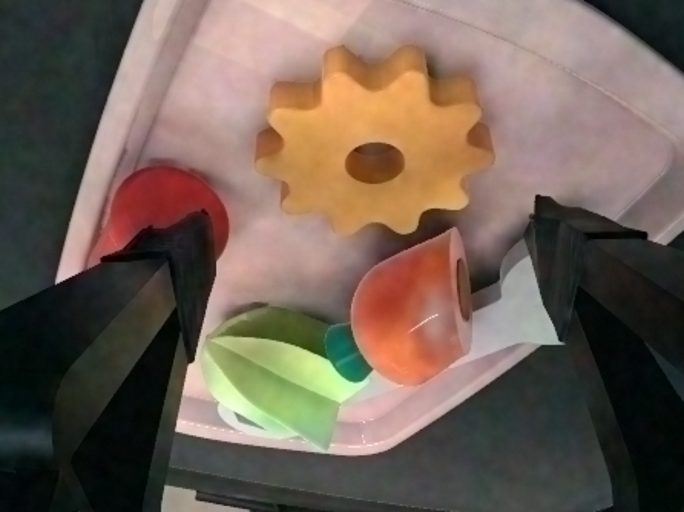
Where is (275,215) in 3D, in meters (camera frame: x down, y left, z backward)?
(-0.011, 0.018, -0.193)

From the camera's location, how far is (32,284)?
8.74 inches

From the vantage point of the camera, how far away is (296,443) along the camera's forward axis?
0.30 metres

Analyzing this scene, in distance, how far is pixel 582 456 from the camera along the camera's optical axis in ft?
1.17

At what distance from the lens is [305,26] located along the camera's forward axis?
145 mm

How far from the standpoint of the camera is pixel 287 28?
0.476ft

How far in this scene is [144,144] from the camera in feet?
0.56

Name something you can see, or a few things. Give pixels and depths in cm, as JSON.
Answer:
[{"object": "green toy vegetable", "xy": [281, 364], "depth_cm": 21.4}]

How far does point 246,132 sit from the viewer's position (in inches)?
6.64

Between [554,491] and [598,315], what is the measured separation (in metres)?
0.31

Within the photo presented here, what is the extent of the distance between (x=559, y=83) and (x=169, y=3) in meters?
0.09

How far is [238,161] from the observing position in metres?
0.18

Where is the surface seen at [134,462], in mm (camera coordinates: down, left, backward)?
(33, 33, -110)

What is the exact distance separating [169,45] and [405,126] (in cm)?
5.2
